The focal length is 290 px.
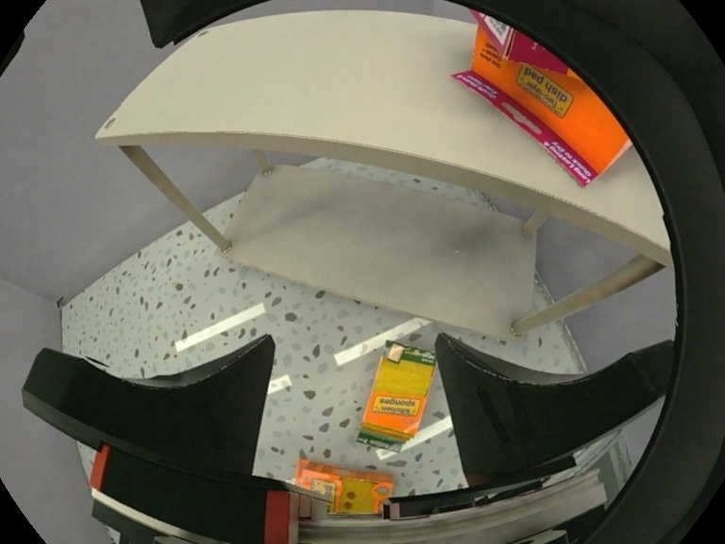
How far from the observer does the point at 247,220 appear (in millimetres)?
452

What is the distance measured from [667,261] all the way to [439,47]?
0.21 metres

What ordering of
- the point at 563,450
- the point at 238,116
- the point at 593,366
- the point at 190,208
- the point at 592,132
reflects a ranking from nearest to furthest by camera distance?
the point at 563,450, the point at 592,132, the point at 238,116, the point at 190,208, the point at 593,366

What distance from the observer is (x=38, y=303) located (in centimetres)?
44.1

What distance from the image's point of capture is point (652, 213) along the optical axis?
3.96 inches

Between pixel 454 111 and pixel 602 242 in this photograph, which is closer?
pixel 454 111

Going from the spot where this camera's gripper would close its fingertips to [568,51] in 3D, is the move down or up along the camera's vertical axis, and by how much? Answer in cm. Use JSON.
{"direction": "up", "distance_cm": 4.2}

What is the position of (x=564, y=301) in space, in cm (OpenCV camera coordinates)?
(20.1, 3.0, 23.7)

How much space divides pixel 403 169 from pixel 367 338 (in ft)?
1.12

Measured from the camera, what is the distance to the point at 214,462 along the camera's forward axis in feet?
0.24

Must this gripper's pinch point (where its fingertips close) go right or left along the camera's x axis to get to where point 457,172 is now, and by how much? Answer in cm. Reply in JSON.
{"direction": "right", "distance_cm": 4.5}

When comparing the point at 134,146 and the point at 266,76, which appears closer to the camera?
the point at 266,76

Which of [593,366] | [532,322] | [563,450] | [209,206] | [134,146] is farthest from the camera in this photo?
[209,206]

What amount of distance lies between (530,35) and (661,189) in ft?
0.04

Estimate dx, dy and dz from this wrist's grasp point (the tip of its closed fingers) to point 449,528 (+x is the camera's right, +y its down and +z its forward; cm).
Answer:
(1.4, 0.2, -11.7)

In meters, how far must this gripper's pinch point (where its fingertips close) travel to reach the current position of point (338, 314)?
0.32

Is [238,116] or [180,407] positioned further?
[238,116]

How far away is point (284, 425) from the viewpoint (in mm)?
395

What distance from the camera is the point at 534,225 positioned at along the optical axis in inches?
14.80

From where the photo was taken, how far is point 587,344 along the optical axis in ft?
1.30

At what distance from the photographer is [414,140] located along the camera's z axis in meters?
0.12

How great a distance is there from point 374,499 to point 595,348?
1.438ft

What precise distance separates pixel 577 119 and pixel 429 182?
1.446 ft

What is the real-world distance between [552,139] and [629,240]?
0.07 meters

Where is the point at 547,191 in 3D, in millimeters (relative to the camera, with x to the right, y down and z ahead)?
(84, -37, 108)

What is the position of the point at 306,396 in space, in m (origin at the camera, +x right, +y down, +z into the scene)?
(-0.087, 0.192, 0.410)

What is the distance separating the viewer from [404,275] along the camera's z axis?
0.40 meters
